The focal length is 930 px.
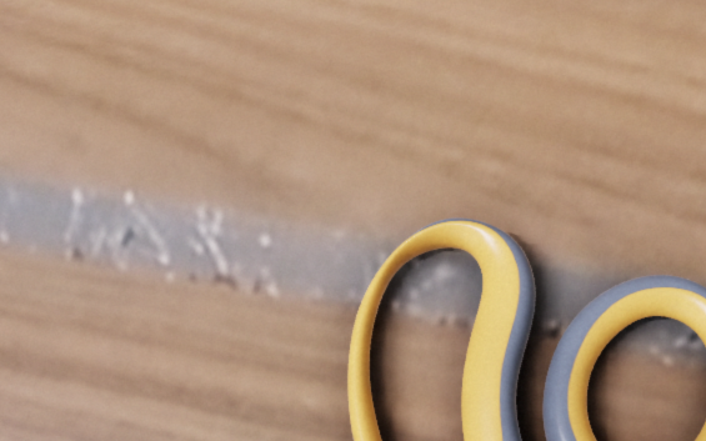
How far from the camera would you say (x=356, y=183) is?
0.231m

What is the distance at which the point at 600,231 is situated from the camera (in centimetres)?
21.9

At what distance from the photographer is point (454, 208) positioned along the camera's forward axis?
22.6 centimetres

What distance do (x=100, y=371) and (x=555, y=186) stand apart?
0.379 ft

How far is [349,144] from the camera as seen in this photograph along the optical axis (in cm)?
23.6

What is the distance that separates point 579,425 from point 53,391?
4.62 inches

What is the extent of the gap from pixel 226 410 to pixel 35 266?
0.061 m

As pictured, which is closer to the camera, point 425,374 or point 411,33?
point 425,374

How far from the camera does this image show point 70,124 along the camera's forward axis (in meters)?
0.246

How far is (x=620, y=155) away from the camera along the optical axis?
0.228m

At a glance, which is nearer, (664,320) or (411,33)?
(664,320)

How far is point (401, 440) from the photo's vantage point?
7.98 inches

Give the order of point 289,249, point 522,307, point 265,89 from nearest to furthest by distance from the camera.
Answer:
1. point 522,307
2. point 289,249
3. point 265,89

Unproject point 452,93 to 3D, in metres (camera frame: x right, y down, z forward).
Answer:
(0.026, -0.033, 0.240)

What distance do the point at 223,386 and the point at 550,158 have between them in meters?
0.096

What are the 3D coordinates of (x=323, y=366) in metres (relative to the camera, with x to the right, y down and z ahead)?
(-0.007, 0.033, 0.212)

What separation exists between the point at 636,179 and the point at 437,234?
53 millimetres

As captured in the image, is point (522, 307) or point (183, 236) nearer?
point (522, 307)

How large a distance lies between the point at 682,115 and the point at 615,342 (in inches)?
2.49

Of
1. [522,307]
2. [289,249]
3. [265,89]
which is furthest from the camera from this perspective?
[265,89]

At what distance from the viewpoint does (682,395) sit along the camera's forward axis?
0.659 feet

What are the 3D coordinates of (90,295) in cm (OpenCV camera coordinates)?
(-6.2, 1.8, 22.5)

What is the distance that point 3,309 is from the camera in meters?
0.225
